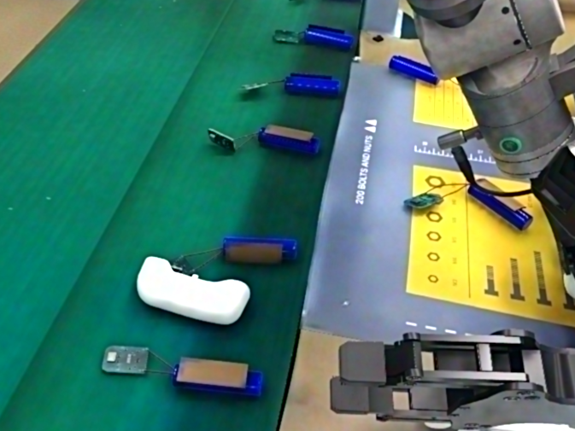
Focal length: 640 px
the point at (409, 76) distance from the battery at (220, 370)	20.2 in
sensor-to-battery at (220, 370) distance	18.8 in
distance between the point at (120, 49) and the point at (3, 217)	13.7 in
depth of the point at (262, 265)	23.2 in
